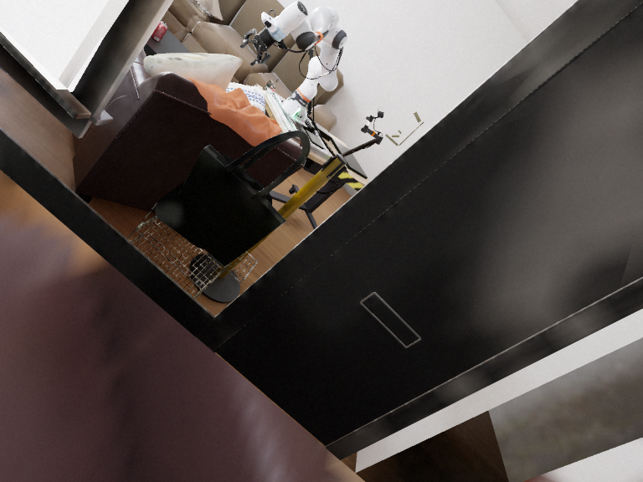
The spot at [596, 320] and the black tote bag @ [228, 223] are 1.51m apart.
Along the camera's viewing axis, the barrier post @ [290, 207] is 1.91m out.
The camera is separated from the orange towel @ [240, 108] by 1.71m.
